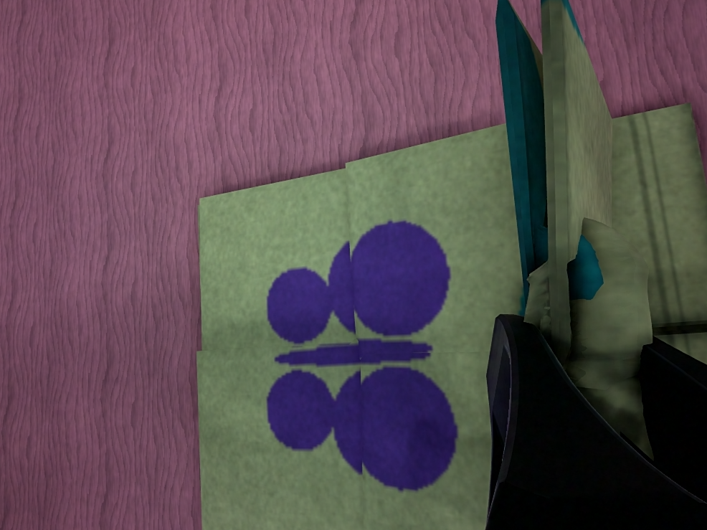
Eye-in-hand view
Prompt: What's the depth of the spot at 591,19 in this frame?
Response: Roughly 193 mm

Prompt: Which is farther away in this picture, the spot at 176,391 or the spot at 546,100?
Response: The spot at 176,391

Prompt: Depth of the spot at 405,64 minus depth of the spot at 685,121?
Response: Roughly 51 mm

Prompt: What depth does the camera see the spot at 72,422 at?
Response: Roughly 268 mm

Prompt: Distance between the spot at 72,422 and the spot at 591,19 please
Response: Roughly 324 mm

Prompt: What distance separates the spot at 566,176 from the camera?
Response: Roughly 100 mm

